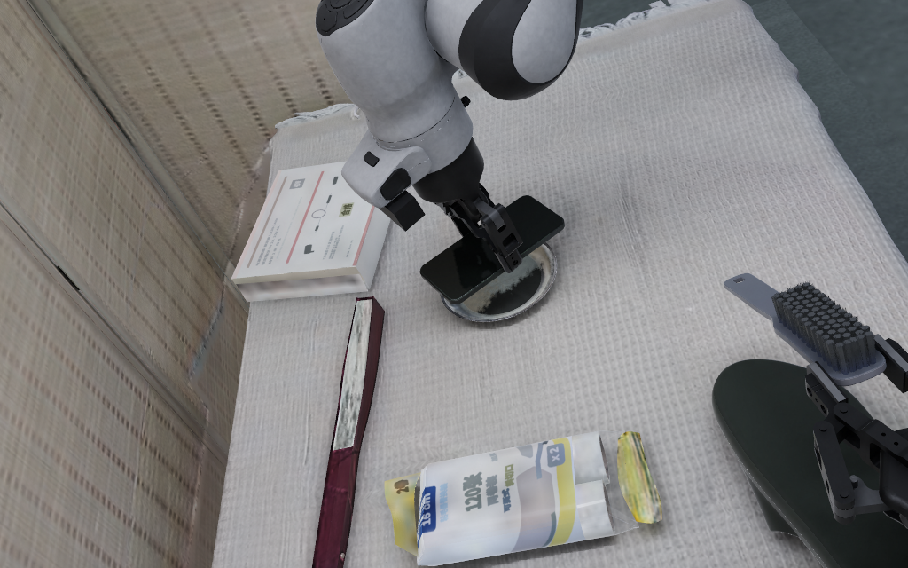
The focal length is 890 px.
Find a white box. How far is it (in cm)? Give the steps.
Pixel: (334, 232)
Endpoints: (250, 235), (389, 223)
Size in pixels = sqrt((389 - 250)**2 + (235 - 223)**2) = 140 px
Actual size ~ 18.1 cm
Depth = focal length * actual size / size in pixels = 890 * 18.1 / 140 = 115.1 cm
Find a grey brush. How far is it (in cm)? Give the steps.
Pixel: (793, 311)
Endpoints: (788, 344), (829, 298)
Size in pixels = sqrt((829 - 788)**2 + (344 - 298)**2) = 62 px
Actual size ~ 4.3 cm
Depth = focal length * actual size / size in pixels = 890 * 4.3 / 62 = 61.7 cm
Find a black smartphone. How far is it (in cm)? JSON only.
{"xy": [463, 276], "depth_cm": 95.1}
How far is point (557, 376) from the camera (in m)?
0.900
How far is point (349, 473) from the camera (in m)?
0.878
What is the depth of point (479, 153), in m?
0.869
